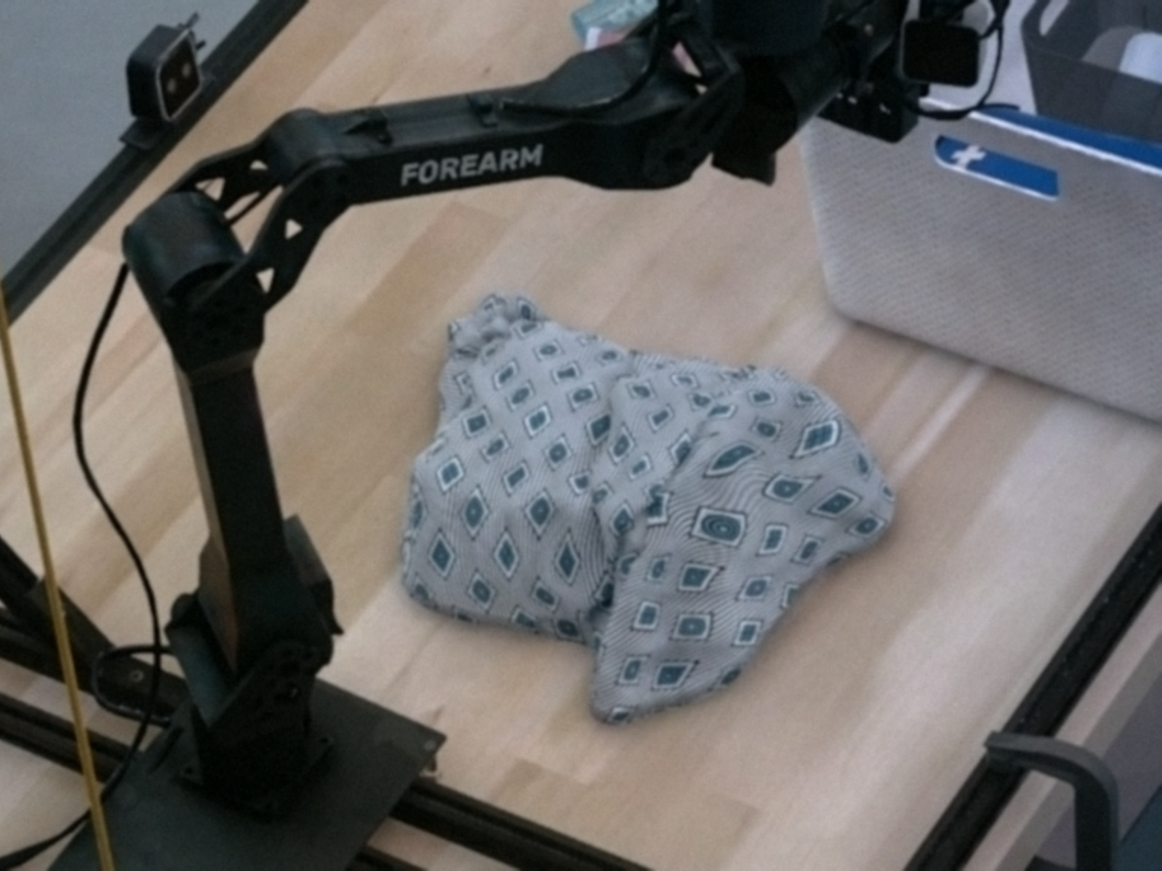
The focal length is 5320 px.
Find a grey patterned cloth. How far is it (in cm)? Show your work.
Location: (546, 493)
Endpoints: (413, 462), (807, 580)
Size in the image = sqrt((807 - 413)^2 + (580 - 462)^2) = 411 px
Actual size ≈ 23.7 cm
Depth = focal length * actual size / size in the image = 5320 * 23.7 / 411 = 306.8 cm
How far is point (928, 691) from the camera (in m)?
2.989
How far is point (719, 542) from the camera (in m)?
3.006
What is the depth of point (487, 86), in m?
3.395
